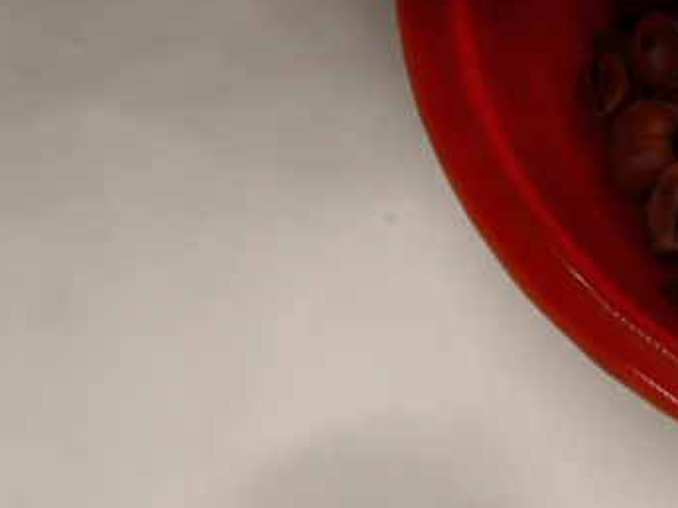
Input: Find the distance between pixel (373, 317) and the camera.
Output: I'd estimate 295 millimetres.
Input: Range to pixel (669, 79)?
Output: The camera is 265 millimetres from pixel (669, 79).
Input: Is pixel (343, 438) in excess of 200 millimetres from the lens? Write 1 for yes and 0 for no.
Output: 1
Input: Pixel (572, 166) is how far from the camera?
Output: Its depth is about 258 millimetres.
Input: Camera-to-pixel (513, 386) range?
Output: I'd estimate 285 millimetres.
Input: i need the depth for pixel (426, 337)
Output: Around 291 millimetres.
